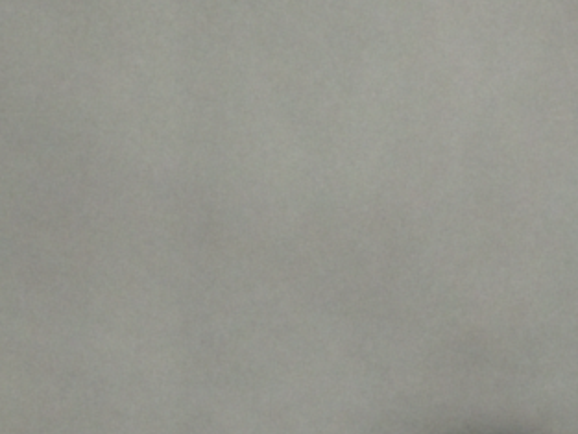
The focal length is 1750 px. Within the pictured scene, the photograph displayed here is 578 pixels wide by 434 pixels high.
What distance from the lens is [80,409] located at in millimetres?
157

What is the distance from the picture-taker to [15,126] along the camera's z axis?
139mm

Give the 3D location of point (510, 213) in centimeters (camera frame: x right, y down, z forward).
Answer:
(1.8, 0.0, 14.4)

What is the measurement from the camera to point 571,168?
0.142 m

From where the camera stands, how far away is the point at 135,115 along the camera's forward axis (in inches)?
5.44

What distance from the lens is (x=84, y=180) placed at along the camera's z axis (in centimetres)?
14.2

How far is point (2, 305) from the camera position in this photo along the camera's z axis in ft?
0.491

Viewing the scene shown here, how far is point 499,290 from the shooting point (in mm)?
149

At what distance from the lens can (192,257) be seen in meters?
0.147

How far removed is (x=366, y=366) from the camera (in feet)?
0.506
